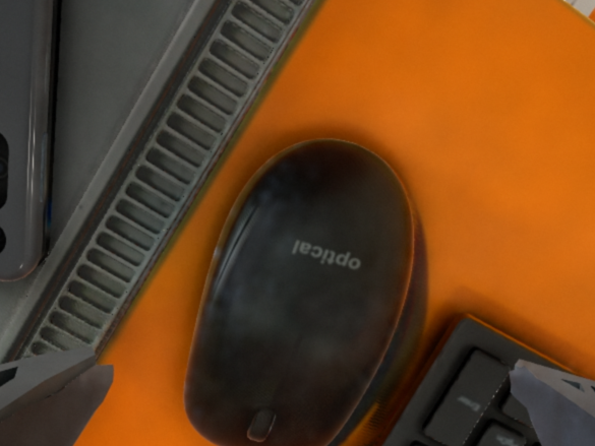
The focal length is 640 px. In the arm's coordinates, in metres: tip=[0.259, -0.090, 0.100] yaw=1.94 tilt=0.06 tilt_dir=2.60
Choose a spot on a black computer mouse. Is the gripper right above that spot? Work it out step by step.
Black computer mouse: pixel (316, 259)
Spot straight below the gripper: (305, 284)
Error right in the image ≈ 0.003 m
Error up in the image ≈ 0.007 m
Image right, in the arm's axes = (cos(yaw), sin(yaw)) = (cos(1.94), sin(1.94)) = (-0.361, 0.933)
Image up, in the arm's axes = (-sin(yaw), cos(yaw)) = (-0.933, -0.361)
Move = error right · image right + error up · image up = 0.003 · (-0.361, 0.933) + 0.007 · (-0.933, -0.361) = (-0.008, 0.000) m
Goal = tip + move = (0.259, -0.090) + (-0.008, 0.000) = (0.251, -0.090) m
Length of the move = √((-0.008)² + 0.000²) = 0.008 m
Lined up (within 0.02 m)? 0.008 < 0.02, so yes
